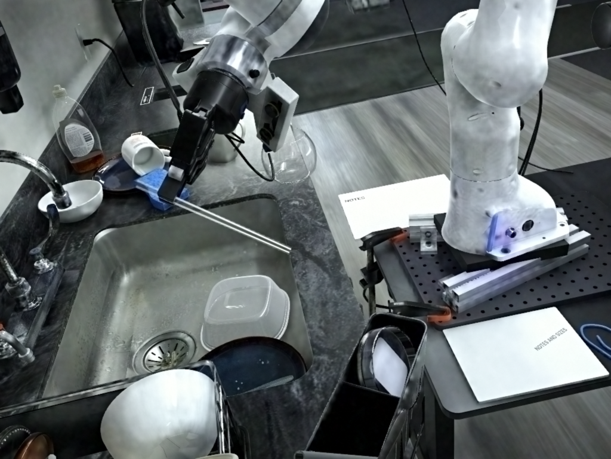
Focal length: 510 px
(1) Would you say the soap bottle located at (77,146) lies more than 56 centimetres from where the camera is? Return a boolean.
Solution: true
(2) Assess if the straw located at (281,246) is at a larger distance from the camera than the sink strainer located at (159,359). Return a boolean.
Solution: false
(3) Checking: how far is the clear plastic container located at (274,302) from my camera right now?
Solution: 96.5 centimetres
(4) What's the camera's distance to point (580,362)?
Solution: 77.7 centimetres
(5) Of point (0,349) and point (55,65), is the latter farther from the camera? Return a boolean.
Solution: true
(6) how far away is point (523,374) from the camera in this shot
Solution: 77.5 centimetres
